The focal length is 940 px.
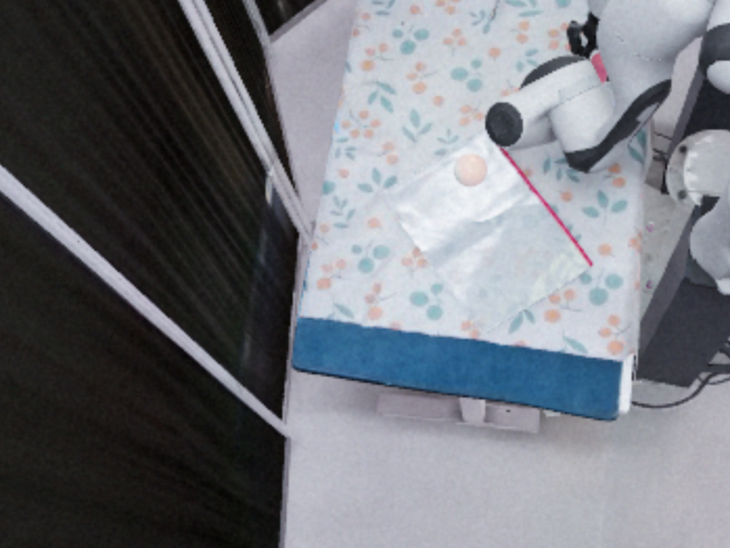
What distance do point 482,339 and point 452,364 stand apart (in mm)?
69

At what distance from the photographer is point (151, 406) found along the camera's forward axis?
1426mm

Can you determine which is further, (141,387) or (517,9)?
(517,9)

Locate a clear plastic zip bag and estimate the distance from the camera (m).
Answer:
[498,275], 1.709 m

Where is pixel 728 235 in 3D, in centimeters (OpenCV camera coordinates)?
(58.6, -6.2, 152.9)

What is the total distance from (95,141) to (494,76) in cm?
87.1

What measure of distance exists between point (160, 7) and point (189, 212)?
351 millimetres

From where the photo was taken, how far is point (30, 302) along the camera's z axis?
106.7cm

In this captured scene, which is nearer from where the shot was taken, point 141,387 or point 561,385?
point 141,387

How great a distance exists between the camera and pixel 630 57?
120.9 cm

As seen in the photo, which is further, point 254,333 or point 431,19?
point 254,333

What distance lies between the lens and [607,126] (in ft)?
4.425

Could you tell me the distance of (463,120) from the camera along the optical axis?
6.013 feet

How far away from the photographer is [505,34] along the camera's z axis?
188.5 centimetres

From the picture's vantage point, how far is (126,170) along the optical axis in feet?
4.543

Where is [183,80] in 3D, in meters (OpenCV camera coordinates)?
(-0.312, -0.331, 1.614)

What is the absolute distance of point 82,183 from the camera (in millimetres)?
1246

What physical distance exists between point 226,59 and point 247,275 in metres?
0.463
